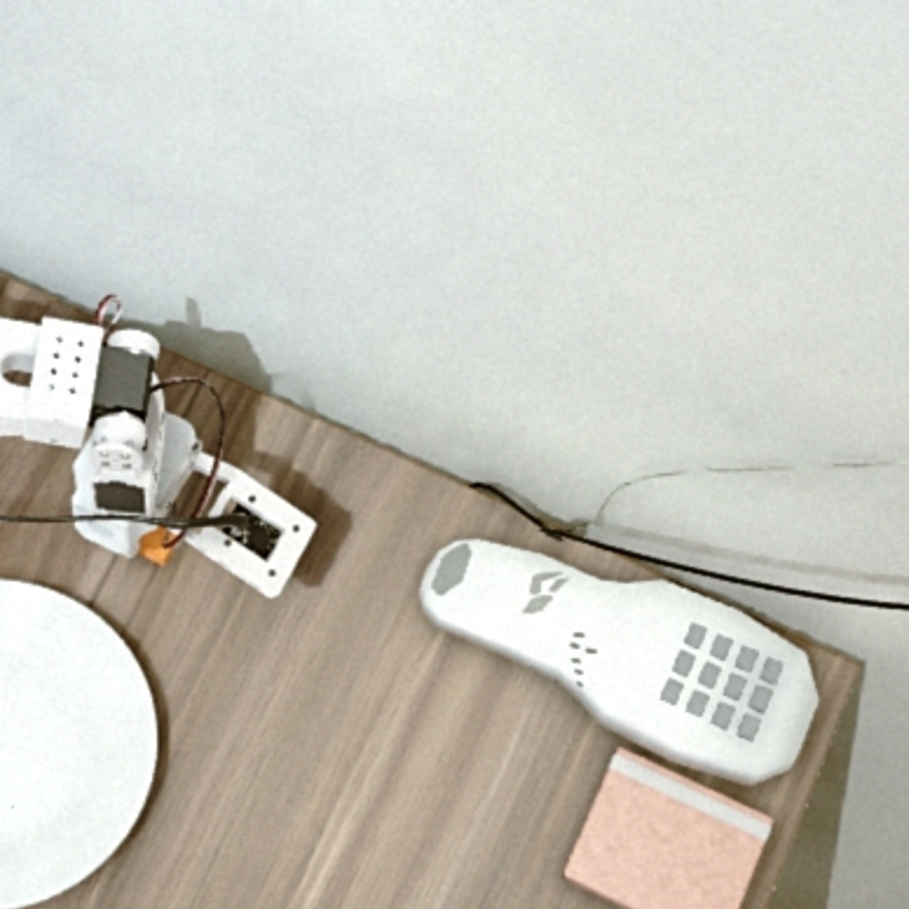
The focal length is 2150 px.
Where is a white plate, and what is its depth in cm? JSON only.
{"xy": [48, 746], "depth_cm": 109.2}
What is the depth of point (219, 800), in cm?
108.8
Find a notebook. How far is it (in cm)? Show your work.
Position in the image: (622, 849)
Edge pixels: (589, 813), (746, 886)
Span in the image = √((746 − 589)² + (886 − 813)²) = 173 px
Actual span ≈ 8.5 cm
Depth = focal length × actual span / span in the image = 2150 × 8.5 / 173 = 105.6 cm
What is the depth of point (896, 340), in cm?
89.7
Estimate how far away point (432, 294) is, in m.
1.040
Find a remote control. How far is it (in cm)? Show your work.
Position in the image: (589, 631)
Edge pixels: (438, 552), (805, 736)
Span in the image = √((805 − 438)² + (736 − 552)²) = 411 px
Actual span ≈ 20.9 cm
Depth = focal length × actual span / span in the image = 2150 × 20.9 / 411 = 109.3 cm
